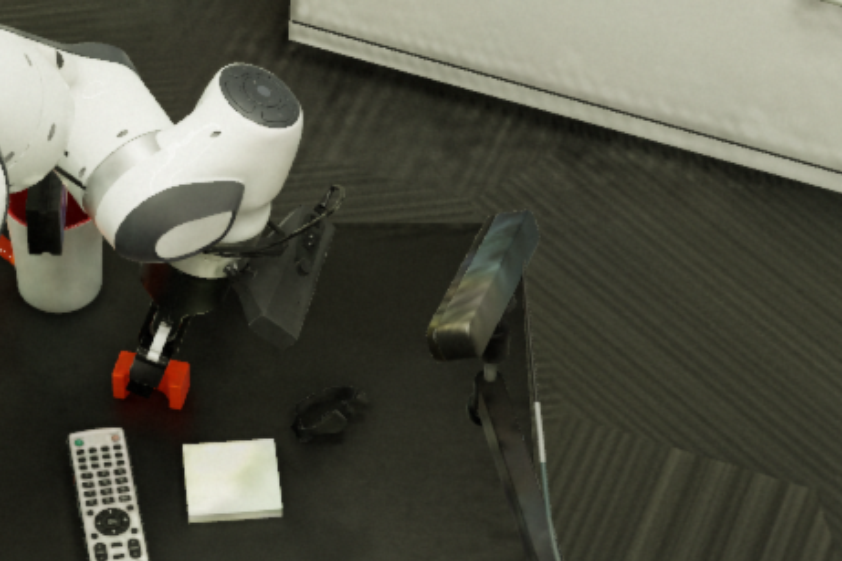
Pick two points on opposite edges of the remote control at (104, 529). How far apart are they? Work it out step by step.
True size ~ 4.9 cm
Endpoints: (82, 534), (142, 523)
Size in the image = sqrt((142 - 82)**2 + (534 - 523)**2) = 61 px
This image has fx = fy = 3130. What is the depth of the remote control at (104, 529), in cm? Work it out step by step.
Distance = focal length * true size / size in the image = 3130 * 4.9 / 61 = 251.4 cm
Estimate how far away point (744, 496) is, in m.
3.71
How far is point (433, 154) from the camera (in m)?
4.08
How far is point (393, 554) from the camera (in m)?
2.56
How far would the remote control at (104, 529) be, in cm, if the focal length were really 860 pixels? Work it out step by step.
Distance = focal length * true size / size in the image = 860 * 4.9 / 61 = 69.1 cm
